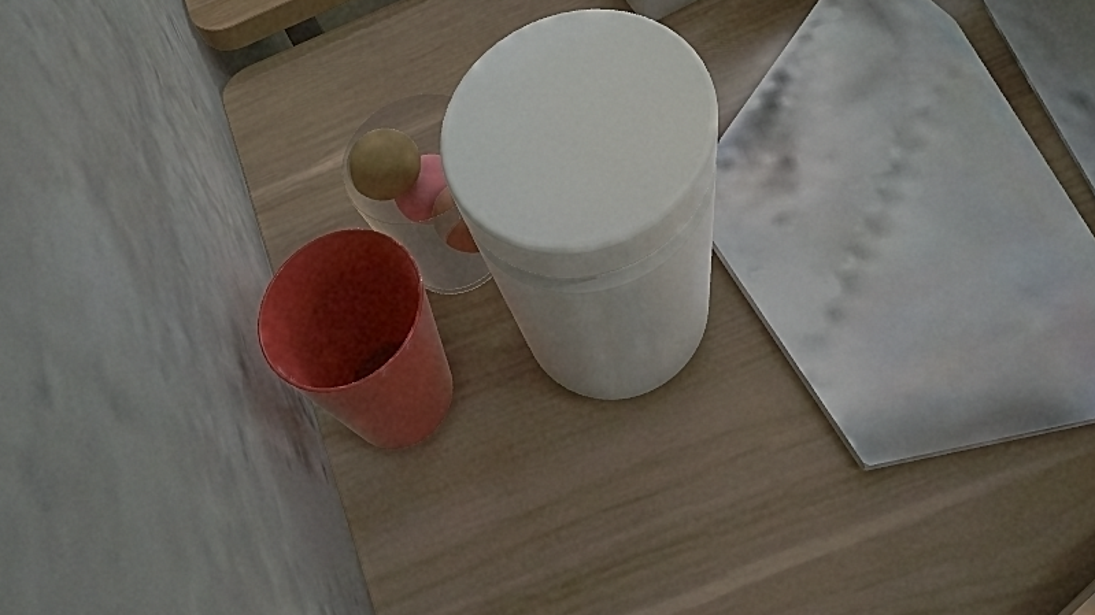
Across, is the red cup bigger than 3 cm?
yes
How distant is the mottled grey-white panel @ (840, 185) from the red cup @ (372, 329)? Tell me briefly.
Around 28.8 cm.
